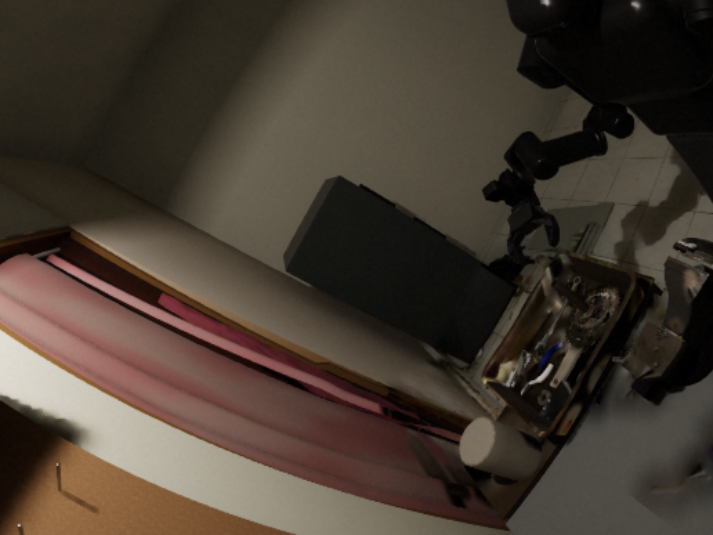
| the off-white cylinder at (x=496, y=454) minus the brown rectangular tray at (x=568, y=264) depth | -22.7 cm |
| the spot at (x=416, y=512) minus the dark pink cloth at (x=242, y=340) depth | -48.6 cm |
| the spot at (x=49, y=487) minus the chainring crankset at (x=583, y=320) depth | -48.4 cm |
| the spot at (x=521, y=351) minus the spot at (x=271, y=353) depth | -26.6 cm |
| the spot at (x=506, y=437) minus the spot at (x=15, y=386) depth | 30.2 cm |
